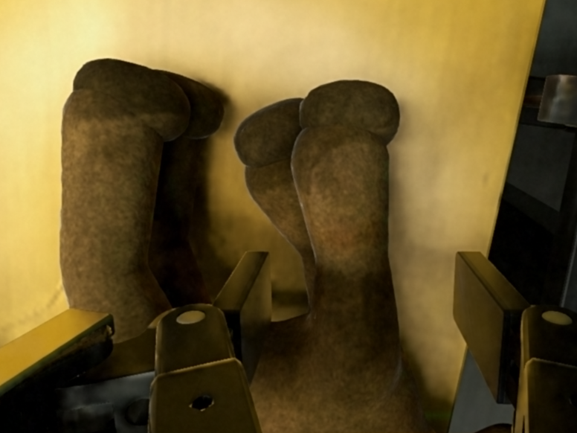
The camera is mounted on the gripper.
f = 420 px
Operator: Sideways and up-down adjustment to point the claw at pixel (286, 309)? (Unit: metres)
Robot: left 0.029, down 0.033
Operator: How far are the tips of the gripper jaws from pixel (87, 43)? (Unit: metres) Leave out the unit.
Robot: 0.134
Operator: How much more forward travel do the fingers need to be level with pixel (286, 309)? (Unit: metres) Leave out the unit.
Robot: 0.045
